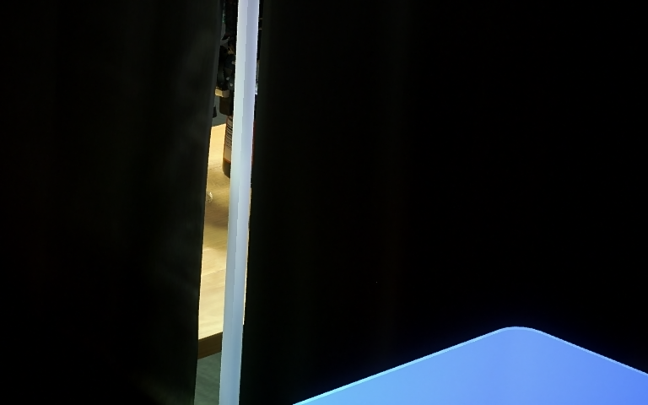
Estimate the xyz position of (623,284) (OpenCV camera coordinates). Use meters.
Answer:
(0.375, 0.103, 3.241)

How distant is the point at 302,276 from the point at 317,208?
79 millimetres

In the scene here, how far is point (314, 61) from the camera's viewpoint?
2838 millimetres

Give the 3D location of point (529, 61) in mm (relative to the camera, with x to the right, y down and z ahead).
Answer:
(243, -167, 3068)

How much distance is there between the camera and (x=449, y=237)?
3.068m

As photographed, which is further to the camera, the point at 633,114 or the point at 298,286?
the point at 633,114

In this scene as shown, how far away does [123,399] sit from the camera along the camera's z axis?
3.032 metres

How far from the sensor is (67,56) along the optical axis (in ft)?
9.857

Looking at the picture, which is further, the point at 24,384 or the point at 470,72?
the point at 24,384

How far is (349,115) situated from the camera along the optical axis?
288.1 centimetres

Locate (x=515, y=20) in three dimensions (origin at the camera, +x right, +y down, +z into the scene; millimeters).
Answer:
(225, -213, 3032)

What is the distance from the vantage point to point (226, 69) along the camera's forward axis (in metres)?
3.471

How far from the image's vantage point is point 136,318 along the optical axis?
297.8 cm

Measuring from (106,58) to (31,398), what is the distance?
48.4 centimetres

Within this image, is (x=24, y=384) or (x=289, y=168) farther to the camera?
(x=24, y=384)

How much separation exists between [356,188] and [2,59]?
19.08 inches

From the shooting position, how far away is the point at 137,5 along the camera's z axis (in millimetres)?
2890

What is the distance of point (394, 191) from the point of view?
2.969 meters

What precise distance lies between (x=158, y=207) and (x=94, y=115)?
0.158m

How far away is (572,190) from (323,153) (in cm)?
42.1
